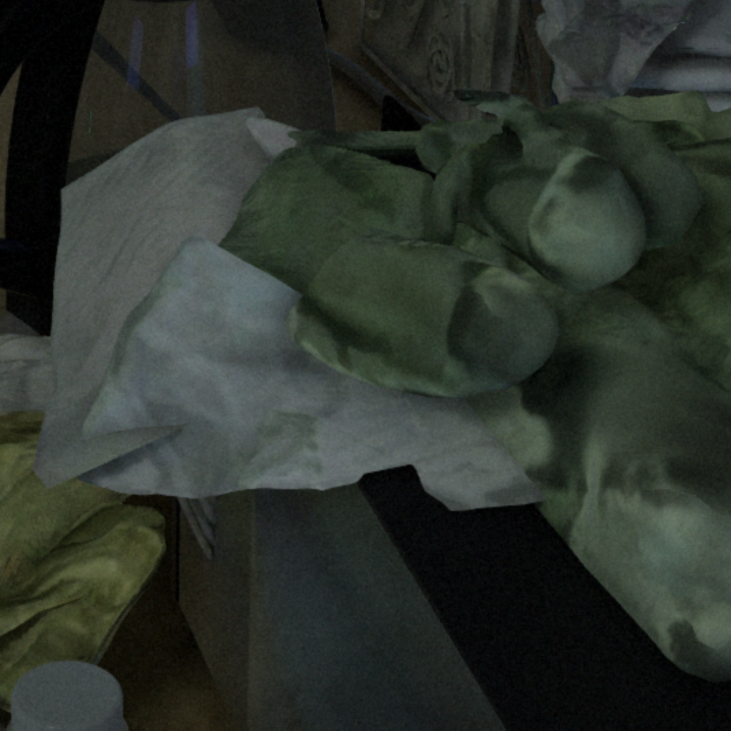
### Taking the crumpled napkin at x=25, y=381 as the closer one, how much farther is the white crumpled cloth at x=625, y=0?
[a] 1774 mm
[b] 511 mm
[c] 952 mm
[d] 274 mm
d

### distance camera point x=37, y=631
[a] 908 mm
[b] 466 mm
a

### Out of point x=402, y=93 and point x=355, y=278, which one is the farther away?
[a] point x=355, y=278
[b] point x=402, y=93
b

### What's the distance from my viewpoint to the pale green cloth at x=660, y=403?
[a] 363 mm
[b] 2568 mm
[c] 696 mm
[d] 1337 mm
c

